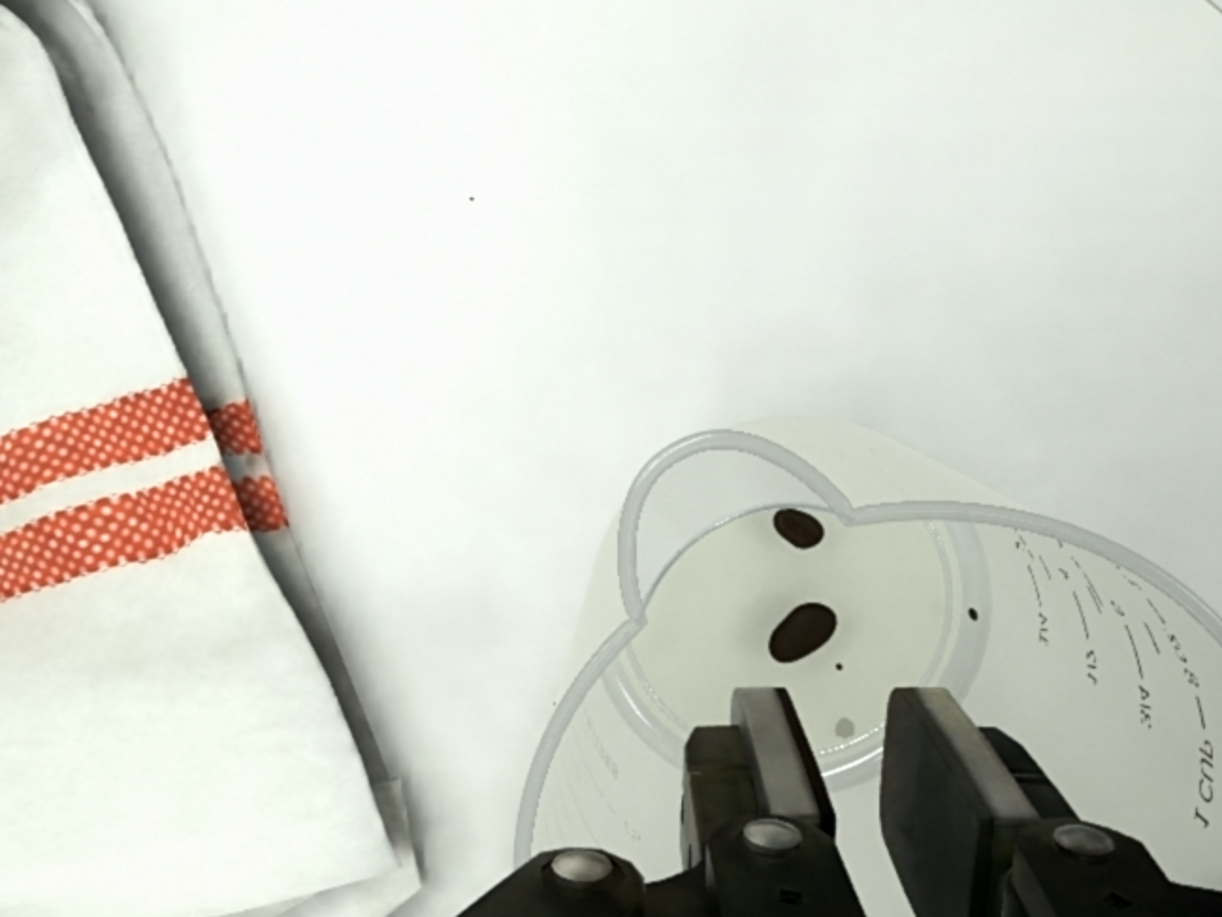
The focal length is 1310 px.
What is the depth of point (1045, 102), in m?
0.196
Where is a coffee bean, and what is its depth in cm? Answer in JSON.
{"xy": [791, 637], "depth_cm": 21.4}
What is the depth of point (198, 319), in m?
0.205
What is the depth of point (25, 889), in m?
0.215
